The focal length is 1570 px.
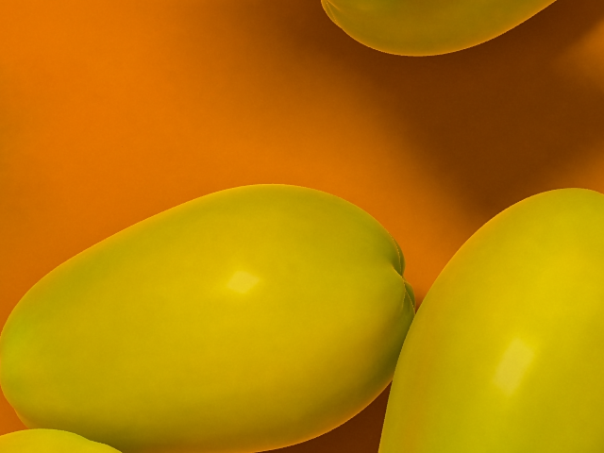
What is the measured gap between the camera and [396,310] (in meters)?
0.374

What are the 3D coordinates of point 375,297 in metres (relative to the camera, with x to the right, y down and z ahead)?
(0.017, 0.017, 0.368)

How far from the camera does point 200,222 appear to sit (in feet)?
1.228

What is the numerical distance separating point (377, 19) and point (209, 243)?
9.3 centimetres

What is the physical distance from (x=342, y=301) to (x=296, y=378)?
0.021 meters

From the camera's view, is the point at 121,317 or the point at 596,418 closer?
the point at 596,418

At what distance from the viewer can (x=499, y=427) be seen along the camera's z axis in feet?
1.103

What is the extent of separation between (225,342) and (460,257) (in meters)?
0.058

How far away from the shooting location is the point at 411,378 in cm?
35.3

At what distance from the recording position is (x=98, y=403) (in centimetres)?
37.5

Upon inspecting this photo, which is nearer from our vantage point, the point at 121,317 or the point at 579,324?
the point at 579,324

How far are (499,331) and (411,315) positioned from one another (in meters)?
0.042

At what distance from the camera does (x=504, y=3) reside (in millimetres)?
426

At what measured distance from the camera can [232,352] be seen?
0.361 m

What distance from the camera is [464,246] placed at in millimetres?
370

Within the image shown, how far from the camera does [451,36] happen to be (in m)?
0.430

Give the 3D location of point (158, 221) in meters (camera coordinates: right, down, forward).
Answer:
(-0.035, -0.001, 0.384)

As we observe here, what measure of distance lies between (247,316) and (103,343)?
3.7cm

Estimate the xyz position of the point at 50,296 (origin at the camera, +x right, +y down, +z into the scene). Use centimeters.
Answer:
(-6.2, 1.7, 38.4)

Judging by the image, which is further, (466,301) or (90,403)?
(90,403)

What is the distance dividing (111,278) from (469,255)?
8.5cm
